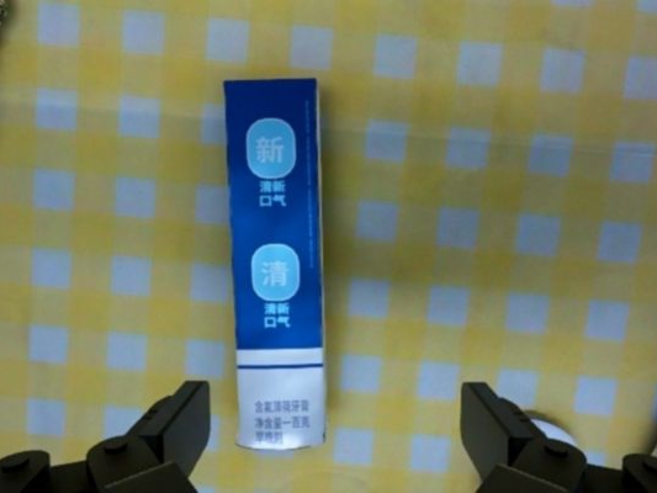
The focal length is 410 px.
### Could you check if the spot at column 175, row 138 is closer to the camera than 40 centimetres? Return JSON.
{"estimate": true}

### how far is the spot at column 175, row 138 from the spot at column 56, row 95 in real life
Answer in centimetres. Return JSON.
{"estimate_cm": 8.4}

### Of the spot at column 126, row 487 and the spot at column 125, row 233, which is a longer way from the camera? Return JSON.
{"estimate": "spot at column 125, row 233"}

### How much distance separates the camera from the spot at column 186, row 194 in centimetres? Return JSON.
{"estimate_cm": 28.0}

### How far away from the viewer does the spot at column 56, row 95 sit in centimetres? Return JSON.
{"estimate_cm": 27.5}

